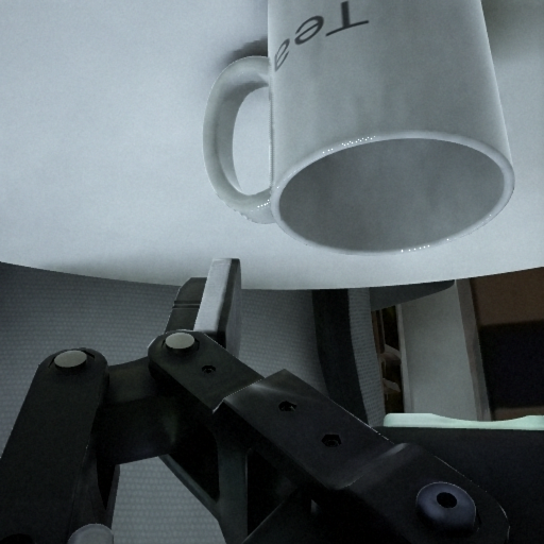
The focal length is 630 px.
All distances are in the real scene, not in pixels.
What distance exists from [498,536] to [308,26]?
0.179 metres

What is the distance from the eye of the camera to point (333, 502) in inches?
3.06

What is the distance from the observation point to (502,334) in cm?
113.5

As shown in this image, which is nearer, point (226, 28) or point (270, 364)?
point (226, 28)

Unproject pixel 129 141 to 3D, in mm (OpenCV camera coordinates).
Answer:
(-78, -71, 343)

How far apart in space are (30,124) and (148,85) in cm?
7.3

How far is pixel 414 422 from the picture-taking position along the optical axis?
0.099 metres

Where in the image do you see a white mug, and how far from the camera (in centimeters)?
(417, 148), 26.3 centimeters

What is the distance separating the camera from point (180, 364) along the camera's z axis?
0.356 ft

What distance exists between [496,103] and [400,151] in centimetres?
6.7

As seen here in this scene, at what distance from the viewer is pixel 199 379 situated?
0.344ft

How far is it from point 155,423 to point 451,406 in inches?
58.11

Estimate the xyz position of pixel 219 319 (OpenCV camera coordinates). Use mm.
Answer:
(-11, 9, 126)

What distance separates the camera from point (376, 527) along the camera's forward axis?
0.236 ft

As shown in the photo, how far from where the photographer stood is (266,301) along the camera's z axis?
0.606 m

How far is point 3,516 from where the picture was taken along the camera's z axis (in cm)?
8.0

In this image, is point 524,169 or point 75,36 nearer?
point 75,36

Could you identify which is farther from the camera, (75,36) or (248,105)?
(248,105)
